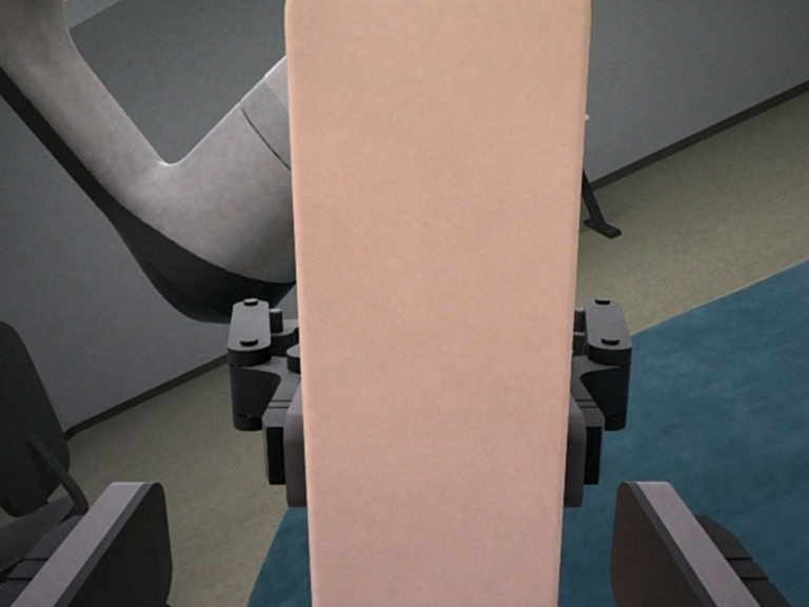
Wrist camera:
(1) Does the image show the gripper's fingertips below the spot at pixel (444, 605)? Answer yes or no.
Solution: no
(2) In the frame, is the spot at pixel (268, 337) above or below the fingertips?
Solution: above
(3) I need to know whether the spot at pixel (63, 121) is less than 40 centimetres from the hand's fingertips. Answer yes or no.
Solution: yes
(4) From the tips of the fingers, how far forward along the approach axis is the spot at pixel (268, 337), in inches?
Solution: 3 inches
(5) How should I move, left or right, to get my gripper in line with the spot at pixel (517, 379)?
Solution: right
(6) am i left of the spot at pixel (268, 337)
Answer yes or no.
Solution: no
